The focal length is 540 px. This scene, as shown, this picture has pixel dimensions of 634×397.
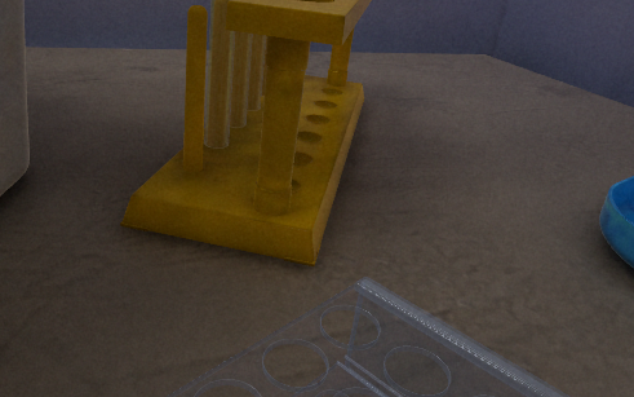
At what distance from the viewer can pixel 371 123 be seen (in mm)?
368

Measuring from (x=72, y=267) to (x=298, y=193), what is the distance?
0.306 feet

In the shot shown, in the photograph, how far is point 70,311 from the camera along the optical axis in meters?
0.17

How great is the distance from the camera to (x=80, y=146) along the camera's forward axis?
0.28 m

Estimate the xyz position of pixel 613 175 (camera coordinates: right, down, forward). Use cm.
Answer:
(17.4, -1.4, 33.6)

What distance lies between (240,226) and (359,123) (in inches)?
7.10

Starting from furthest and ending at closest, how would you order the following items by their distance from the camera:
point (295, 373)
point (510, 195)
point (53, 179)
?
1. point (510, 195)
2. point (53, 179)
3. point (295, 373)

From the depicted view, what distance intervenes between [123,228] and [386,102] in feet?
0.84

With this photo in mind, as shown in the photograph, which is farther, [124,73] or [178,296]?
[124,73]

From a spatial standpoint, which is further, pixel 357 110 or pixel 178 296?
pixel 357 110

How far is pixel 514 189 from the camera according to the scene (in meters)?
0.30

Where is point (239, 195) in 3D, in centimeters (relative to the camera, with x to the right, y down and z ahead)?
(-3.2, -0.1, 22.0)

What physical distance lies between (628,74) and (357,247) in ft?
1.51

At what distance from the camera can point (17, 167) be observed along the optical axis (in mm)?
218

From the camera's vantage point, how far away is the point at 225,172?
0.24 meters

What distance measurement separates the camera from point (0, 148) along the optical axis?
0.659 feet

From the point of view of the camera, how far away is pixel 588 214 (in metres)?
0.28
